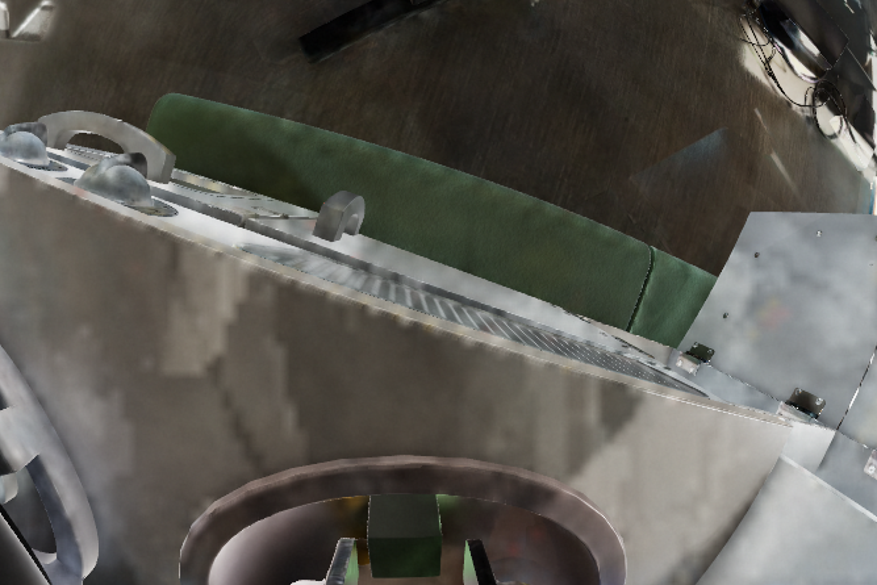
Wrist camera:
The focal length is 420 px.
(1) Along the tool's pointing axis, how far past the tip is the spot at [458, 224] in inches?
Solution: 14.1
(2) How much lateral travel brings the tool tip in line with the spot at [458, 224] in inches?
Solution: 2.2 right
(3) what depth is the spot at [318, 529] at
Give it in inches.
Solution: 6.3
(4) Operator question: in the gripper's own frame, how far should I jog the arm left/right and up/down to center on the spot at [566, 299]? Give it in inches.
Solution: 8.0 right and 4.0 up
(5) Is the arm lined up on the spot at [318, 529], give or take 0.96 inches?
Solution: nope
